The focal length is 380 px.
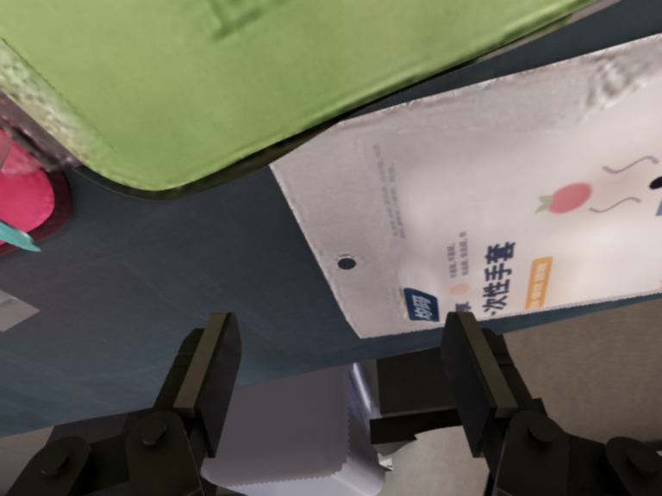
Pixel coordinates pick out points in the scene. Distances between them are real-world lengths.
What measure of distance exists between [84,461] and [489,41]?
16.3cm

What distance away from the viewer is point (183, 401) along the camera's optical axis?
0.092 metres

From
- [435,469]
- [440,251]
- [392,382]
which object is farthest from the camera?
[392,382]

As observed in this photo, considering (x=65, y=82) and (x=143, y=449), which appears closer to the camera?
(x=143, y=449)

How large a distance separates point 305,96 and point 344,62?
0.019m

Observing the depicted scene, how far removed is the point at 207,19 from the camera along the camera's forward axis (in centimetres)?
12.4

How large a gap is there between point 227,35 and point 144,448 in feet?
0.407

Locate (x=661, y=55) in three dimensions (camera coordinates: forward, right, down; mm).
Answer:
(130, 114, -66)

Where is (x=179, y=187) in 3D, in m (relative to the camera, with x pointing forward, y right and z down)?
(0.174, -0.070, -0.028)

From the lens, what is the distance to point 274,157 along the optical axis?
0.162 m

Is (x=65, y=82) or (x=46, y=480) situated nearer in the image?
(x=46, y=480)

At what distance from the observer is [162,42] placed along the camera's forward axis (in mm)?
129

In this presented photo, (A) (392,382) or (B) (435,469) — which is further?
(A) (392,382)

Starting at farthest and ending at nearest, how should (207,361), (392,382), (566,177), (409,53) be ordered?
(392,382)
(566,177)
(409,53)
(207,361)

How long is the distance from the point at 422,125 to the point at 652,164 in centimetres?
9.1

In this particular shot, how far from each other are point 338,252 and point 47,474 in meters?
0.150

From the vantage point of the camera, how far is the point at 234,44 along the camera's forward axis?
0.425 ft

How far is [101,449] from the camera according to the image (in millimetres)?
87

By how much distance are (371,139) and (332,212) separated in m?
0.043

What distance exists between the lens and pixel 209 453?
101 mm

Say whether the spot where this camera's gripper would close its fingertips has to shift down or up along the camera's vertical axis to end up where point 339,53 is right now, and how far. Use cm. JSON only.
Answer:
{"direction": "up", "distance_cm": 9.5}

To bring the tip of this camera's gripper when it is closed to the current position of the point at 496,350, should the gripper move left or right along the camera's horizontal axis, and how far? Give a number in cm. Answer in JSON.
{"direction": "right", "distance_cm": 4.6}

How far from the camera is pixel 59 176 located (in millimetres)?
170

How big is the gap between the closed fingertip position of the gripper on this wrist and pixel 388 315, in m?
0.128

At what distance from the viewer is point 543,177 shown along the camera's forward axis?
0.506ft

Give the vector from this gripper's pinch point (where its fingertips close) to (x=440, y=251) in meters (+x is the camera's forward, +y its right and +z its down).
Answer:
(0.059, 0.051, -0.026)

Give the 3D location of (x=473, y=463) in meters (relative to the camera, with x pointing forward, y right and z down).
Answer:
(0.343, 0.129, 0.196)
